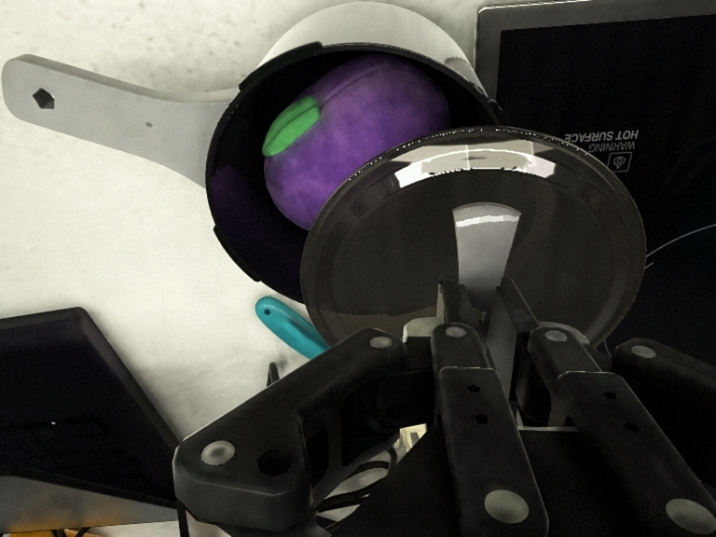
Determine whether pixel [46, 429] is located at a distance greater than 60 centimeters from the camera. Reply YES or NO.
NO
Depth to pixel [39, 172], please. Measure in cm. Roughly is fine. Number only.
29
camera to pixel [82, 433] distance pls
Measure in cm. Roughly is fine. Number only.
41
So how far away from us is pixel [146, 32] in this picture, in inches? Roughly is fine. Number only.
10
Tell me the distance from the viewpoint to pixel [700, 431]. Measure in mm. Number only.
119
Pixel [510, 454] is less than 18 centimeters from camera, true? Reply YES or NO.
YES
